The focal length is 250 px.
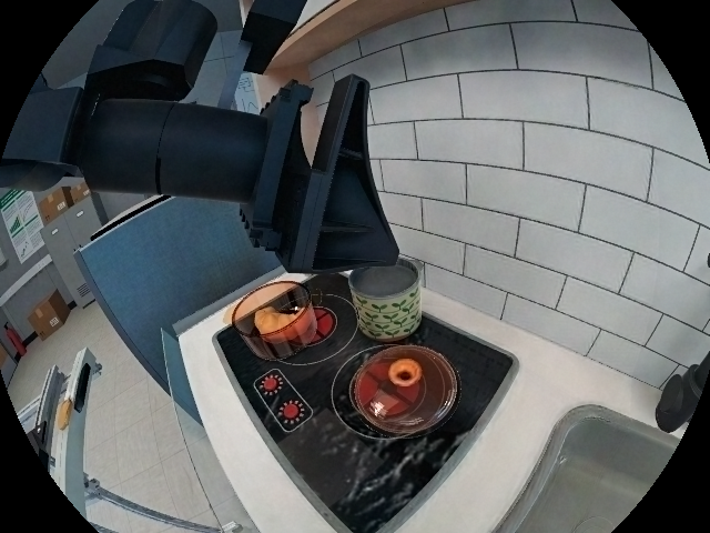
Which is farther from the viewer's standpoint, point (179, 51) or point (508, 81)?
point (508, 81)

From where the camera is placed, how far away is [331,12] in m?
0.123

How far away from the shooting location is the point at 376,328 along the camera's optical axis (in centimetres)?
22.3

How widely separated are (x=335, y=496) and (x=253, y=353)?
0.165 metres

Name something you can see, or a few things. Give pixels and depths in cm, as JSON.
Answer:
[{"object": "clear pot lid", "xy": [407, 379], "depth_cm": 17.1}, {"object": "clear cooking pot", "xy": [277, 292], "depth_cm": 28.1}]

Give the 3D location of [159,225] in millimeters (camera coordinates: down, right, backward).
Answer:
(-71, -342, -350)

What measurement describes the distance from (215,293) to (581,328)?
55.7 cm

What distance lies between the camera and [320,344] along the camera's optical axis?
0.786 ft

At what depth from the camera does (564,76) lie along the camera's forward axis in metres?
0.089

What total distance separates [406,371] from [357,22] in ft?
0.937

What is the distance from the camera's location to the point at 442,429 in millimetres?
147

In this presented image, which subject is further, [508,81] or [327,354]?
[327,354]

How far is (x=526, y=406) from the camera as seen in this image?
14.3 cm

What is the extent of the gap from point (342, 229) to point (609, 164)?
0.590 feet

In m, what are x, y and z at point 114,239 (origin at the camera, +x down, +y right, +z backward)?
(-0.047, -0.411, -0.296)

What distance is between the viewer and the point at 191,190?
114 mm

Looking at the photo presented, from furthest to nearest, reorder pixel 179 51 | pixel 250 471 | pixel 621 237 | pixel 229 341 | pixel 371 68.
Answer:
1. pixel 229 341
2. pixel 371 68
3. pixel 250 471
4. pixel 621 237
5. pixel 179 51

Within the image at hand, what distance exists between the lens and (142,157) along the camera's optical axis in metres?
0.086
